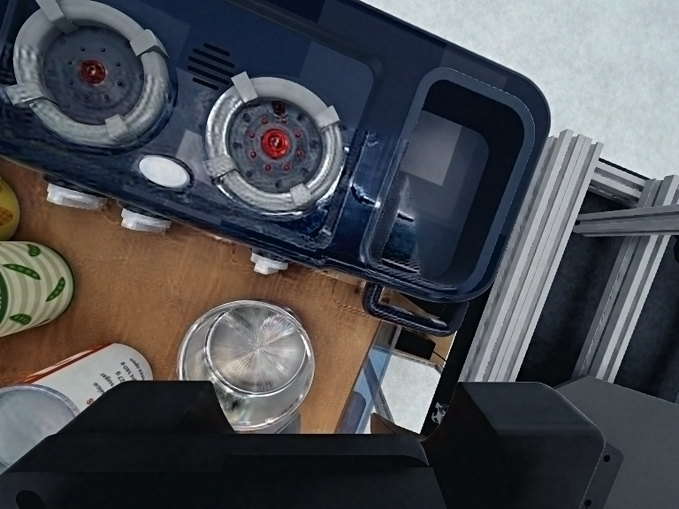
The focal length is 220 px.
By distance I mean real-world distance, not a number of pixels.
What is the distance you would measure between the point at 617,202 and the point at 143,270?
490 mm

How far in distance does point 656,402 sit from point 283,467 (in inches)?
14.09

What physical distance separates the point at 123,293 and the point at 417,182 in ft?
0.851

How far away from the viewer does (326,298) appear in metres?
0.197

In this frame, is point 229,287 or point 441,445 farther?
point 229,287

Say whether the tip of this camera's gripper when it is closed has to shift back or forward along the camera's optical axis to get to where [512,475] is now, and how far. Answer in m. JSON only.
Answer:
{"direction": "back", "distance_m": 0.096}

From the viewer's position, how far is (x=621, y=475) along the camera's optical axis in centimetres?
20.7

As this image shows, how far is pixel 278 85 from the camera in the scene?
0.137m

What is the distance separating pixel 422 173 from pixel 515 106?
0.070m

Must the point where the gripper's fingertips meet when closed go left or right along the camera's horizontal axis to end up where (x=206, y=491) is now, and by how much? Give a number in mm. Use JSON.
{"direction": "left", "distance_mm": 17}

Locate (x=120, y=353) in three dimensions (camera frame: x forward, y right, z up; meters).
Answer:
(0.177, -0.173, -0.079)

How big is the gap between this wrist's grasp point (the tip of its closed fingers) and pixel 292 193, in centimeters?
14.0

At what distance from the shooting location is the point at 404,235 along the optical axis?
184 mm

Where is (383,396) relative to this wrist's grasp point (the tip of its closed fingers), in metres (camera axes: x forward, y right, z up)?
(0.341, 0.095, -0.202)

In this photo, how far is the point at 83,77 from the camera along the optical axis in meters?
0.133

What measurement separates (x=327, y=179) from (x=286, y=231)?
0.043m

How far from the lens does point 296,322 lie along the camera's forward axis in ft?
0.541

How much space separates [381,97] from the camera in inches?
5.83

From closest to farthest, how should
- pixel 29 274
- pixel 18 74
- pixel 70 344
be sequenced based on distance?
pixel 18 74, pixel 29 274, pixel 70 344

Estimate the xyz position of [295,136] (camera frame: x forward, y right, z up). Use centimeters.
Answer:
(14.5, -2.8, 7.6)

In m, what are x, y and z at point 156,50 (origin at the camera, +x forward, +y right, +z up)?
(0.133, -0.108, 0.121)

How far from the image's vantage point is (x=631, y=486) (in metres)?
0.208

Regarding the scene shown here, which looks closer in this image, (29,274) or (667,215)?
(29,274)

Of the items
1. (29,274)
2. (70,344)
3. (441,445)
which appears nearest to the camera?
(441,445)

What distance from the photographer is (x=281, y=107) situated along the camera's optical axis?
5.65 inches

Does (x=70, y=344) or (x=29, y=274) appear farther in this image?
(x=70, y=344)

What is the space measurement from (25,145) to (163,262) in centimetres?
9.9
